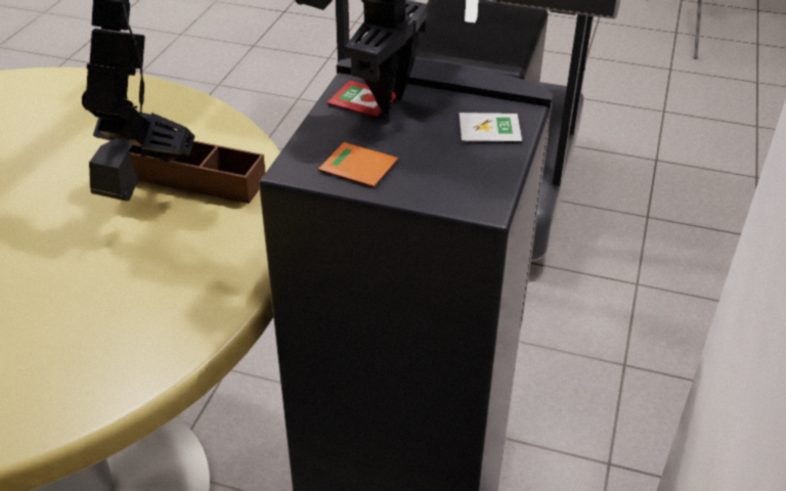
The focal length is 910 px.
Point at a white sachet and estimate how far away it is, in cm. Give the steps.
Position in the image: (493, 130)
Edges: (460, 127), (519, 127)
Span in the image = 519 - 460 = 59 px
Physical span ≈ 7.5 cm
Distance = focal length * physical span / span in the image = 910 * 7.5 / 59 = 115.7 cm
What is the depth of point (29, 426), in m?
1.102
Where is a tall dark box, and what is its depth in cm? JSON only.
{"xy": [346, 276], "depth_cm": 111.6}
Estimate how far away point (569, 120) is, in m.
2.217
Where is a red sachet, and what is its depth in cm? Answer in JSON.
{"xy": [350, 96], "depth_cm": 119.8}
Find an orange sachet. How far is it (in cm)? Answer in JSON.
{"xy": [367, 174], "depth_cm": 106.4}
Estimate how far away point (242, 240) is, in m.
1.373
